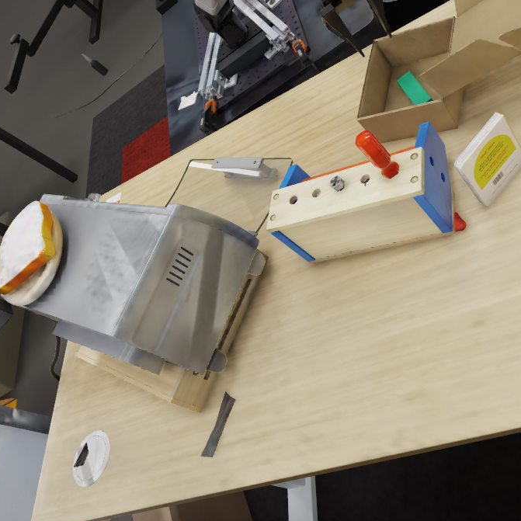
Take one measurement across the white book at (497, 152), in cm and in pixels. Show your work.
True size ≈ 9.1 cm
Opposite edges: (469, 187), (513, 133)
Size in the image = √((513 − 469)² + (187 − 133)²) = 70 px
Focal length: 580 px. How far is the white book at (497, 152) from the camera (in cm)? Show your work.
Depth = focal length × true size / size in the image = 580 × 9.1 / 70 = 75.4 cm
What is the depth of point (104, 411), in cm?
104.6
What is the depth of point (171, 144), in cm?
144.9
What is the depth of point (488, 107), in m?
0.89
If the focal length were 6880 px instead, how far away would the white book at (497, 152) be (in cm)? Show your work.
Depth = focal length × true size / size in the image = 6880 × 9.1 / 70 = 894.4 cm
